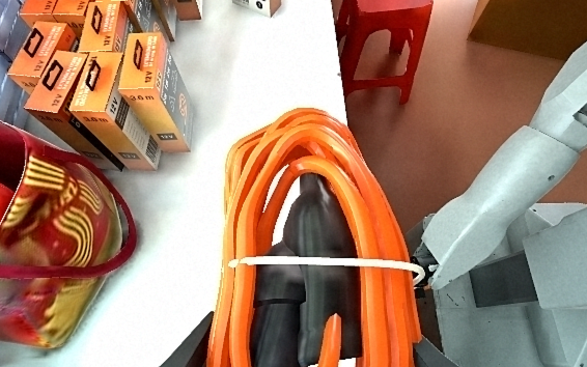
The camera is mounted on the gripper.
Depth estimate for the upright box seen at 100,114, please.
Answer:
Approximately 43.5 cm.
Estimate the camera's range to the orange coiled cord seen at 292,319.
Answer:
Approximately 9.7 cm.
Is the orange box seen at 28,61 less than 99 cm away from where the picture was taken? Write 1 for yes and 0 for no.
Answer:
1
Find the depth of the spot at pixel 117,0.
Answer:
Approximately 52.1 cm.
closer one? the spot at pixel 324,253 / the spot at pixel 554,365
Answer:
The spot at pixel 324,253.
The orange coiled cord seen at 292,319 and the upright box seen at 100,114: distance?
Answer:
Approximately 44.9 cm.
